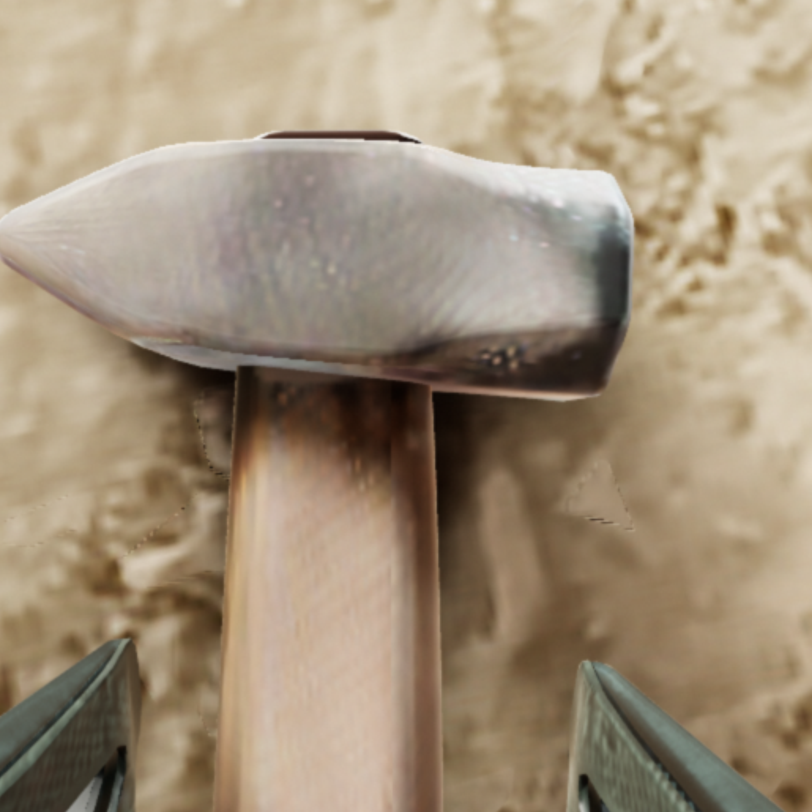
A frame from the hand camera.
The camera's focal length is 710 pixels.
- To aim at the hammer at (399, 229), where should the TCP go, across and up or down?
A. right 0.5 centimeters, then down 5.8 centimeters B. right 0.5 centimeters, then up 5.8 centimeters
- B. right 0.5 centimeters, then up 5.8 centimeters
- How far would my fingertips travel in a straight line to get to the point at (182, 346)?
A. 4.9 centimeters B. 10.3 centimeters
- A. 4.9 centimeters
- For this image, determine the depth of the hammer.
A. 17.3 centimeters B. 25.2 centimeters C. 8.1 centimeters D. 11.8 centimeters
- C. 8.1 centimeters
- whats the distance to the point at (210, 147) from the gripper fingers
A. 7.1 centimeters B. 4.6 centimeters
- A. 7.1 centimeters
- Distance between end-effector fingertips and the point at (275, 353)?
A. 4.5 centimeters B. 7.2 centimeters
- A. 4.5 centimeters
